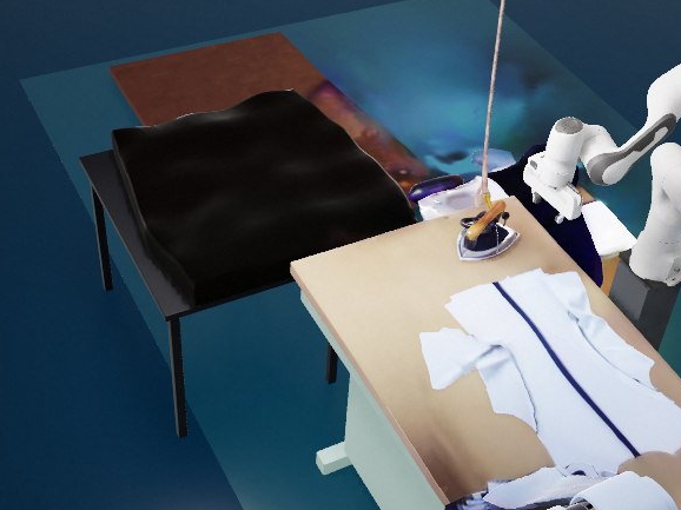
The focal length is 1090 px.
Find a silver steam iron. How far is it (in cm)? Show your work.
Location: (480, 227)
Endpoints: (475, 216), (495, 256)
Apparent size = sqrt((495 - 475)^2 + (256 - 216)^2) = 45 px
True size: about 13.6 cm
Distance = focal length * true size / apparent size = 1090 * 13.6 / 45 = 329.4 cm
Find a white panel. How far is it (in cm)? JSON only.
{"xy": [603, 219], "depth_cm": 379.6}
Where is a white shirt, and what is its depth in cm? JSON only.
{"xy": [562, 342], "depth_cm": 299.9}
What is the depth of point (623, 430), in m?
2.783
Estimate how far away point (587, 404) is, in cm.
283.7
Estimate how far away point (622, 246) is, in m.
3.696
